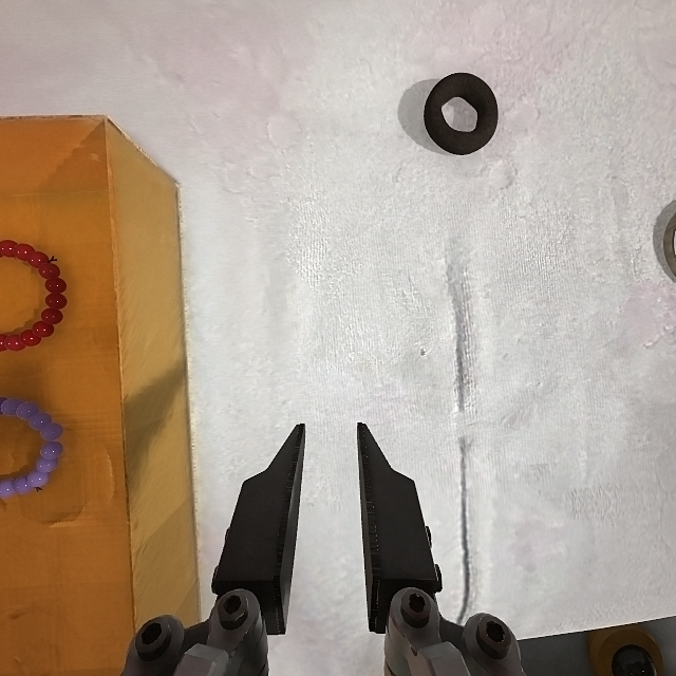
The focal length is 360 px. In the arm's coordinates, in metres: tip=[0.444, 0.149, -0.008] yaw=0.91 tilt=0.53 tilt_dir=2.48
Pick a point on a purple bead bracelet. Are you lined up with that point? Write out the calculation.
Purple bead bracelet: at (20, 486)
Where the gripper would land: (333, 406)
Error right in the picture ≈ -0.176 m
Error up in the picture ≈ -0.044 m
Picture right, in the arm's axes = (cos(yaw), sin(yaw)) = (cos(0.91), sin(0.91)) = (0.614, 0.790)
Picture up, in the arm's axes = (-sin(yaw), cos(yaw)) = (-0.790, 0.614)
Move = error right × picture right + error up × picture up = -0.176 × (0.614, 0.790) + (-0.044) × (-0.790, 0.614) = (-0.073, -0.166) m
Target = tip + move = (0.444, 0.149) + (-0.073, -0.166) = (0.371, -0.017) m
Distance to move = √((-0.073)² + (-0.166)²) = 0.181 m
Lined up (within 0.02 m)? 0.181 ≥ 0.02, so no
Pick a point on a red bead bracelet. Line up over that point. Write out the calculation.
Red bead bracelet: at (52, 279)
Where the gripper would land: (333, 406)
Error right in the picture ≈ -0.159 m
Error up in the picture ≈ 0.071 m
Picture right, in the arm's axes = (cos(yaw), sin(yaw)) = (cos(0.91), sin(0.91)) = (0.614, 0.790)
Picture up, in the arm's axes = (-sin(yaw), cos(yaw)) = (-0.790, 0.614)
Move = error right × picture right + error up × picture up = -0.159 × (0.614, 0.790) + 0.071 × (-0.790, 0.614) = (-0.154, -0.082) m
Target = tip + move = (0.444, 0.149) + (-0.154, -0.082) = (0.290, 0.067) m
Distance to move = √((-0.154)² + (-0.082)²) = 0.174 m
Lined up before moving (within 0.02 m)? 0.174 ≥ 0.02, so no
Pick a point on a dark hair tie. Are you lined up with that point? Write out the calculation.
Dark hair tie: at (446, 93)
Where the gripper would land: (333, 406)
Error right in the picture ≈ 0.067 m
Error up in the picture ≈ 0.189 m
Picture right, in the arm's axes = (cos(yaw), sin(yaw)) = (cos(0.91), sin(0.91)) = (0.614, 0.790)
Picture up, in the arm's axes = (-sin(yaw), cos(yaw)) = (-0.790, 0.614)
Move = error right × picture right + error up × picture up = 0.067 × (0.614, 0.790) + 0.189 × (-0.790, 0.614) = (-0.108, 0.169) m
Target = tip + move = (0.444, 0.149) + (-0.108, 0.169) = (0.336, 0.318) m
Distance to move = √((-0.108)² + 0.169²) = 0.201 m
Lined up (within 0.02 m)? 0.201 ≥ 0.02, so no
